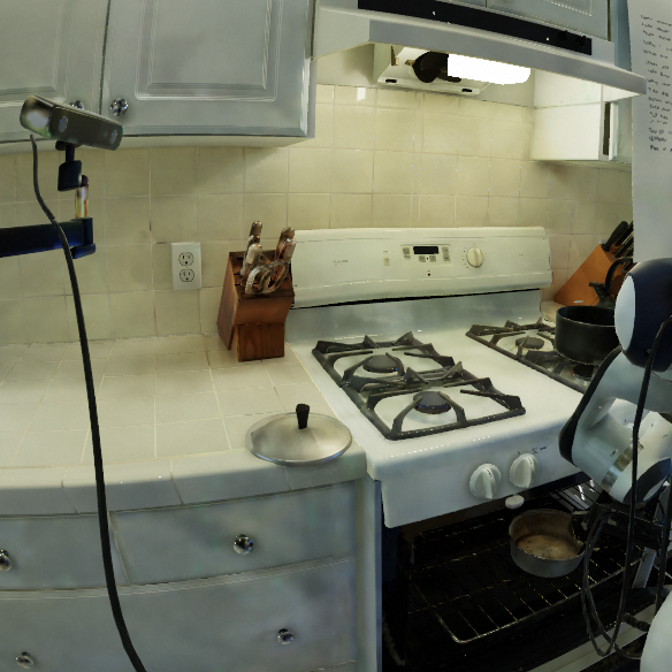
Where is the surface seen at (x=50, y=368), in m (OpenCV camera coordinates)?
(-0.606, 0.081, 1.004)

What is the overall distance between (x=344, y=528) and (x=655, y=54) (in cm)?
135.2

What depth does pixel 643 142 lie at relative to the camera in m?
1.10

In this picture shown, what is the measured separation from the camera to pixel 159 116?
2.695ft

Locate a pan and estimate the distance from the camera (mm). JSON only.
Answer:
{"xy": [552, 551], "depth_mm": 930}

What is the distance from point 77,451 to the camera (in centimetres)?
70.9

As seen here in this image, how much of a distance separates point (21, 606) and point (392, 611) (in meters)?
0.64

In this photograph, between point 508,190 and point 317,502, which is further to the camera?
point 508,190

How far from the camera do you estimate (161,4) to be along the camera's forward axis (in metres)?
0.76

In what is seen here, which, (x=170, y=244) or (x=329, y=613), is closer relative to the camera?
(x=329, y=613)

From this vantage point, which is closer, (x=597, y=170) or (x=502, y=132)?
(x=502, y=132)

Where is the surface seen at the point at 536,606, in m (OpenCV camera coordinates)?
(0.464, 0.676, 1.105)

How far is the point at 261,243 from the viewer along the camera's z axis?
125.0cm

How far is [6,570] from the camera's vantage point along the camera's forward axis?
62.4 centimetres

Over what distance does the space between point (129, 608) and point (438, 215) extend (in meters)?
1.17

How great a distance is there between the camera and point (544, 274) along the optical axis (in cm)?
136.8

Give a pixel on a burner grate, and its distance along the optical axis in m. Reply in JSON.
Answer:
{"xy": [356, 387], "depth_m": 0.980}

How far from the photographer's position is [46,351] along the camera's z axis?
110.0 cm

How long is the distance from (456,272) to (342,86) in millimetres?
547
